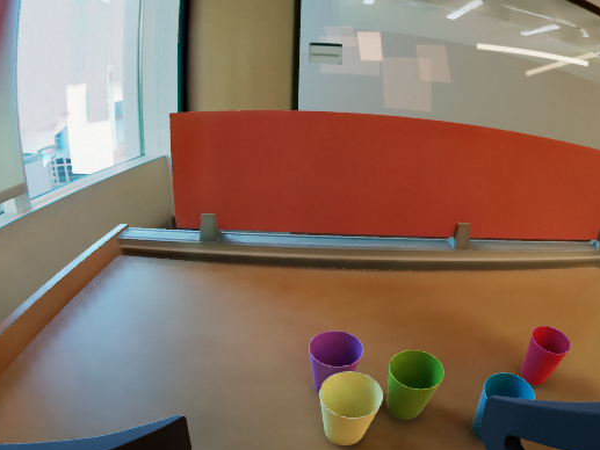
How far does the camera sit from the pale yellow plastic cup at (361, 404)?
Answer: Roughly 0.404m.
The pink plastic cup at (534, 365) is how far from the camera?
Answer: It's 0.420m away.
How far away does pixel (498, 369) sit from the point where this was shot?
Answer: It's roughly 0.480m from the lens.
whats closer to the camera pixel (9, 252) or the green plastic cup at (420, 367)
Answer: The green plastic cup at (420, 367), it seems.
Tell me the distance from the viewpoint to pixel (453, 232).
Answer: The camera is 0.848m from pixel (453, 232).
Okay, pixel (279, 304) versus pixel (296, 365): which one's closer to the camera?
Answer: Pixel (296, 365) is closer to the camera.
